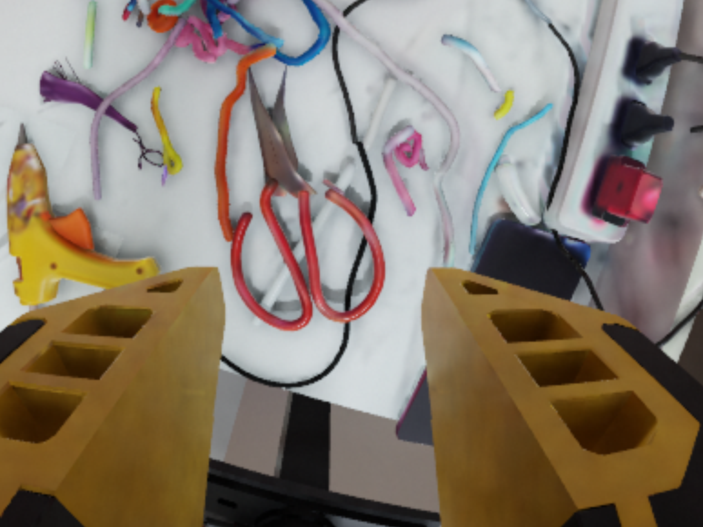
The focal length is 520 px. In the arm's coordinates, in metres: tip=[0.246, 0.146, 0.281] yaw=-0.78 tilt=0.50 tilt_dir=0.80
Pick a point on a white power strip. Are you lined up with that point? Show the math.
White power strip: pixel (656, 2)
Spot straight below the gripper: (328, 193)
Offset right in the image: about 0.212 m
Offset up in the image: about 0.130 m
Image right, in the arm's axes = (cos(yaw), sin(yaw)) = (cos(-0.78), sin(-0.78)) = (0.711, -0.703)
Image up, in the arm's axes = (-sin(yaw), cos(yaw)) = (0.703, 0.711)
Move = offset right * image right + offset up * image up = 0.212 * (0.711, -0.703) + 0.130 * (0.703, 0.711) = (0.242, -0.057) m
New position = tip + move = (0.246, 0.146) + (0.242, -0.057) = (0.488, 0.089) m
Distance to move = sqrt(0.242^2 + (-0.057)^2) = 0.249 m
Lined up (within 0.02 m)? 0.249 >= 0.02, so no
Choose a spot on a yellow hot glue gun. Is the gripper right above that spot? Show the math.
Yellow hot glue gun: pixel (60, 242)
Spot straight below the gripper: (328, 193)
Offset right in the image: about -0.173 m
Offset up in the image: about -0.029 m
Image right, in the arm's axes = (cos(yaw), sin(yaw)) = (cos(-0.78), sin(-0.78)) = (0.711, -0.703)
Image up, in the arm's axes = (-sin(yaw), cos(yaw)) = (0.703, 0.711)
Move = offset right * image right + offset up * image up = -0.173 * (0.711, -0.703) + (-0.029) * (0.703, 0.711) = (-0.143, 0.101) m
New position = tip + move = (0.246, 0.146) + (-0.143, 0.101) = (0.103, 0.247) m
Distance to move = sqrt((-0.143)^2 + 0.101^2) = 0.175 m
Lined up (within 0.02 m)? 0.175 >= 0.02, so no
